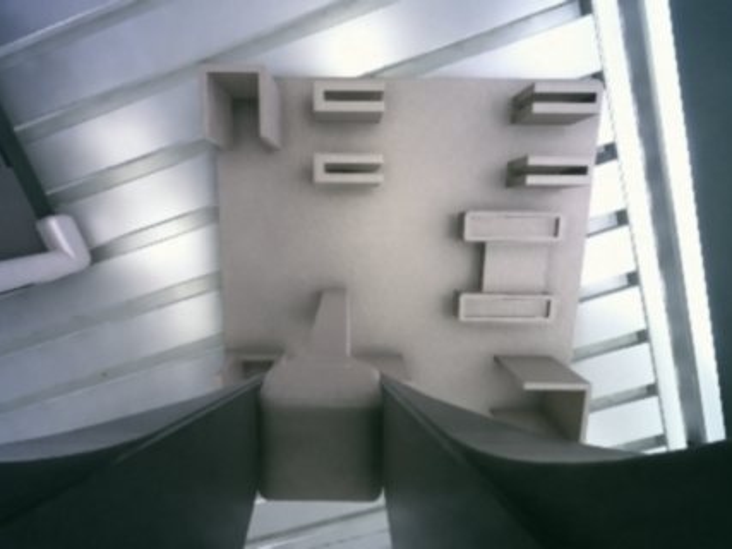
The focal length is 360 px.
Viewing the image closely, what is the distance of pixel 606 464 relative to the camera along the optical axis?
1.9cm

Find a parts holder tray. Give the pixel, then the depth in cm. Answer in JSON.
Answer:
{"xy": [336, 182], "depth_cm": 18.3}

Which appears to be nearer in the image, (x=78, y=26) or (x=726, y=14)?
(x=78, y=26)

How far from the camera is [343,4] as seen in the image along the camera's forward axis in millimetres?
200

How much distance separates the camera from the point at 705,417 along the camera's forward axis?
10.16 inches

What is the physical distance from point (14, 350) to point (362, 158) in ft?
0.91

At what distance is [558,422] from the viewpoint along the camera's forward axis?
217 millimetres

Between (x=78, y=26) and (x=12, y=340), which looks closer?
(x=78, y=26)

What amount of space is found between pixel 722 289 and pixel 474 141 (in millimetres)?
1303

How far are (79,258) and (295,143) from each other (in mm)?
147

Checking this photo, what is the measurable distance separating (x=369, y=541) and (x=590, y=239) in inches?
10.41

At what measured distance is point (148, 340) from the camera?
23.1cm

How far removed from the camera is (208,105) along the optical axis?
6.39 inches

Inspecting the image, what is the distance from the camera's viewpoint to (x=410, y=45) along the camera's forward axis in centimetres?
20.2

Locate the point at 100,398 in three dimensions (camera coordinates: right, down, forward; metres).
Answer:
(-0.187, 0.087, 0.238)

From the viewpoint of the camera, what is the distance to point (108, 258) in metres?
0.22

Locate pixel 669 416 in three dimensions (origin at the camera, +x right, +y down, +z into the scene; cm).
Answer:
(20.5, 9.6, 25.7)
